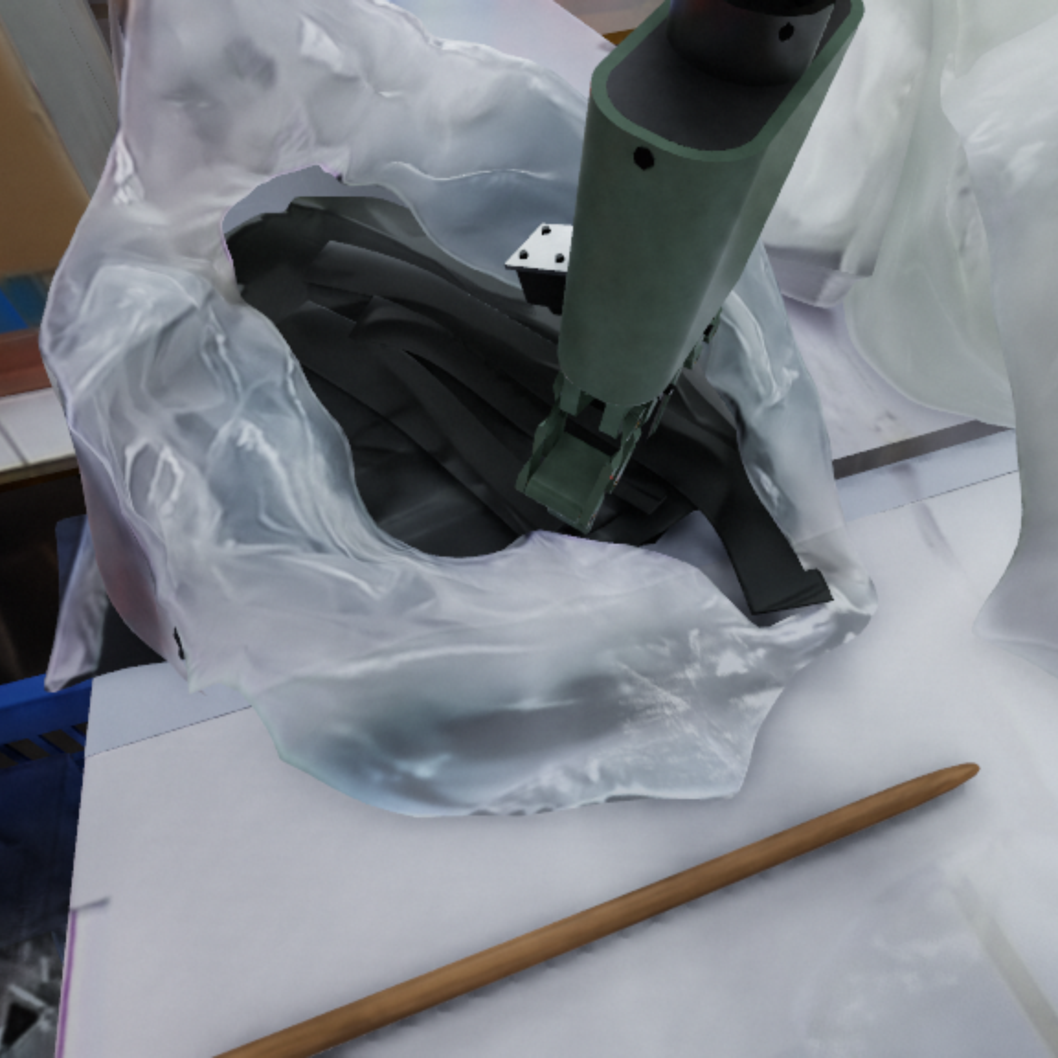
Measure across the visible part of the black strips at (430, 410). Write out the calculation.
True span ≈ 3.5 cm
Edge pixels: (410, 437), (447, 389)
Span in the image = √((447 - 410)² + (437 - 389)²) = 61 px
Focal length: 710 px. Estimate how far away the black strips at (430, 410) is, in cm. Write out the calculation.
Depth = focal length × true span / span in the image = 710 × 3.5 / 61 = 40.7 cm
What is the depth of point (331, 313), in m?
0.412
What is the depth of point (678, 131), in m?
0.157
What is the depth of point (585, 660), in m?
0.316
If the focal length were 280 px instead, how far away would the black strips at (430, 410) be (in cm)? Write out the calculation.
Depth = focal length × true span / span in the image = 280 × 3.5 / 61 = 16.1 cm
